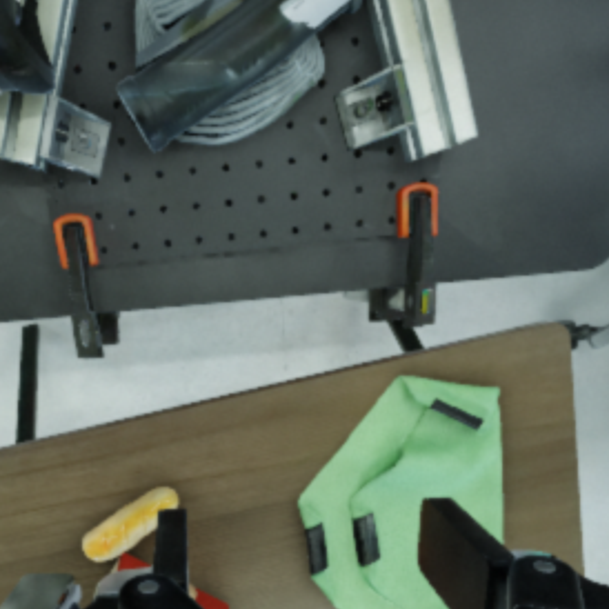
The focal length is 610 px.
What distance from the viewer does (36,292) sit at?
0.482 m

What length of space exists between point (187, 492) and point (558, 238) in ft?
1.240

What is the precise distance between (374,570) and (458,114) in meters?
0.386

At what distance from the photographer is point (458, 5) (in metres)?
0.528

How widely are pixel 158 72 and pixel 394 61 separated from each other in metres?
0.165

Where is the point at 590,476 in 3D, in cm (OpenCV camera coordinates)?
(61.8, 39.2, 139.9)

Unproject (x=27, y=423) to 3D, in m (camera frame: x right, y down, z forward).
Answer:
(-0.469, 0.198, 0.954)

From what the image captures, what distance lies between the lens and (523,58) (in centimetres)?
54.1

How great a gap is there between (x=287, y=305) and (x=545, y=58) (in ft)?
2.509

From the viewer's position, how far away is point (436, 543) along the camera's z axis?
0.152 m

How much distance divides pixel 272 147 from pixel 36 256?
202 mm

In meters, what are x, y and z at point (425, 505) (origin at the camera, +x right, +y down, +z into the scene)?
(0.031, 0.054, 0.160)

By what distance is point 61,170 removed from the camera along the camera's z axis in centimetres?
47.0

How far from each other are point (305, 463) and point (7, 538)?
284mm

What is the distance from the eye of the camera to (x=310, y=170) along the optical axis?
505 mm

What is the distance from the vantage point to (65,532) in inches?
19.85

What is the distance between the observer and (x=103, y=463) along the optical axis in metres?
0.507

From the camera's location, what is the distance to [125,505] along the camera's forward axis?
20.21 inches
